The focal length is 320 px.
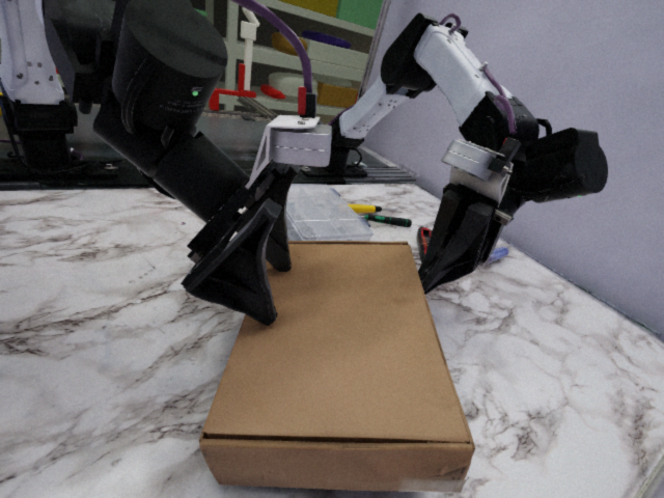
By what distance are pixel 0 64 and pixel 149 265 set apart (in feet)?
1.18

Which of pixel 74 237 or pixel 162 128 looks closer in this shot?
pixel 162 128

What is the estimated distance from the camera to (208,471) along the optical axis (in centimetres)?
25.4

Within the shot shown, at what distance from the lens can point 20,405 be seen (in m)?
0.27

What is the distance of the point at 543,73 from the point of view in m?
0.71

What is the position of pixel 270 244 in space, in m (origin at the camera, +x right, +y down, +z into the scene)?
(-0.069, -0.005, 0.360)

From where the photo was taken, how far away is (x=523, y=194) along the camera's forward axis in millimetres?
370

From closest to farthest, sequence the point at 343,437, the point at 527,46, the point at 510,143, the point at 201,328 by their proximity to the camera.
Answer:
the point at 343,437, the point at 510,143, the point at 201,328, the point at 527,46

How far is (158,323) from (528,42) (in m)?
0.92

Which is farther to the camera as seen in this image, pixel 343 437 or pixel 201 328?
pixel 201 328

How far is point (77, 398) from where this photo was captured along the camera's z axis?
0.28 m

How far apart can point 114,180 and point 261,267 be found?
521 mm

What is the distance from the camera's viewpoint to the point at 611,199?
0.63m

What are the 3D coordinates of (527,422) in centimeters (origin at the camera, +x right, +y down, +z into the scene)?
(21.3, 19.0, 35.3)

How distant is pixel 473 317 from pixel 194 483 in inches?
15.98

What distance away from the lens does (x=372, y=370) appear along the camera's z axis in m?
0.26

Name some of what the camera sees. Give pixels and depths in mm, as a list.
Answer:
- brown cardboard box [338,330]: 297 mm

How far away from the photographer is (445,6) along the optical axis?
35.23 inches
